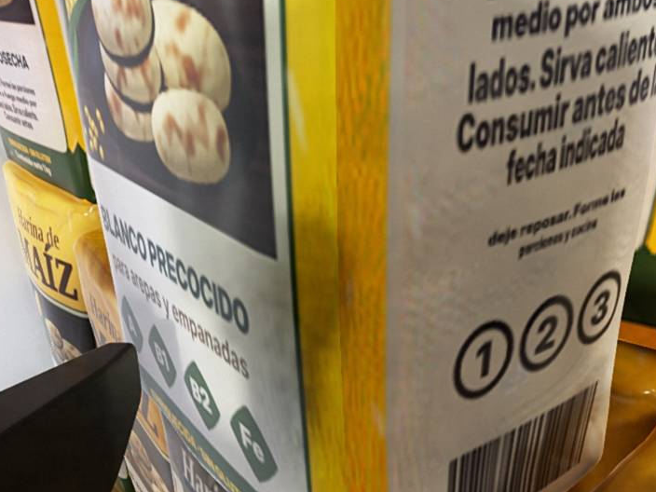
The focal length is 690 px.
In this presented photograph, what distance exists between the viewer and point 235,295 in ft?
0.34

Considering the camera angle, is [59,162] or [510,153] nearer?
[510,153]

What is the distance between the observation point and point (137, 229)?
5.26 inches

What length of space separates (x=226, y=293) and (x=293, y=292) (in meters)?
0.02

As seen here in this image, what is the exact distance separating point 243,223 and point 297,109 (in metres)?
0.02

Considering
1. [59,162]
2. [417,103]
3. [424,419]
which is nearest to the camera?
[417,103]

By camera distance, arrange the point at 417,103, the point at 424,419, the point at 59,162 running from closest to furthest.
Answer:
1. the point at 417,103
2. the point at 424,419
3. the point at 59,162

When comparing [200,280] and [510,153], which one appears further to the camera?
[200,280]

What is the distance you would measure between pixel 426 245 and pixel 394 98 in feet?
0.07

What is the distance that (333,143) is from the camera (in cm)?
8.2

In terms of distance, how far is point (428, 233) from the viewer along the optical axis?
89 mm

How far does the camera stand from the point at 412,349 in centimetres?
9.5

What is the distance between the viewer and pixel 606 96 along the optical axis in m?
0.10

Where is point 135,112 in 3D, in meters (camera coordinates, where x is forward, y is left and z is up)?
(0.117, 0.033, 0.023)

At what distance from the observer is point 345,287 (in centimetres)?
9.0

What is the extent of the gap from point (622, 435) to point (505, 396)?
78 millimetres

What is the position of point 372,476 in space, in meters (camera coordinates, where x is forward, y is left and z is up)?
(0.103, -0.007, -0.035)

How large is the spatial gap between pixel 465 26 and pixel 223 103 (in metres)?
0.03

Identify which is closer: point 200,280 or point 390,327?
point 390,327

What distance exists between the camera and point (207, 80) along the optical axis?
3.66 inches

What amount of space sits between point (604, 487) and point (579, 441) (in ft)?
0.04

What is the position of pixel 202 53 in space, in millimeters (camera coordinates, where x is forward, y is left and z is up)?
(92, 17, 26)

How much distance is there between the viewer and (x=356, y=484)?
10.4cm
